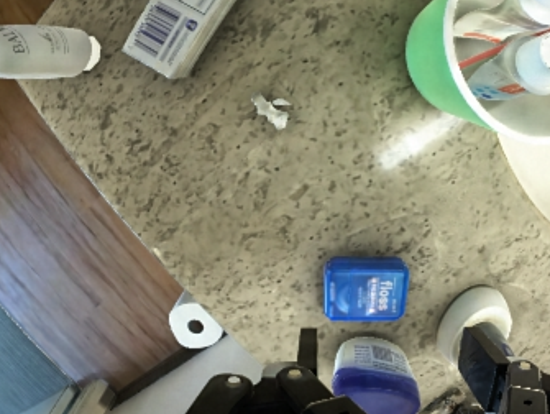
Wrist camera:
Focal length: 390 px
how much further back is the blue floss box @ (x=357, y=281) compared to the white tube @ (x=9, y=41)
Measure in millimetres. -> 92
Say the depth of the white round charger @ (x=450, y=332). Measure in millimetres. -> 225
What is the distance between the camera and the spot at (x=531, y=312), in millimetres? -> 235
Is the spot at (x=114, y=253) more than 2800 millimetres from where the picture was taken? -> no
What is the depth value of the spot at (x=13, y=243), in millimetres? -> 1293
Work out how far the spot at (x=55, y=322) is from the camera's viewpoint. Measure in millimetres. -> 1385
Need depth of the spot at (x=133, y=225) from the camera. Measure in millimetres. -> 249
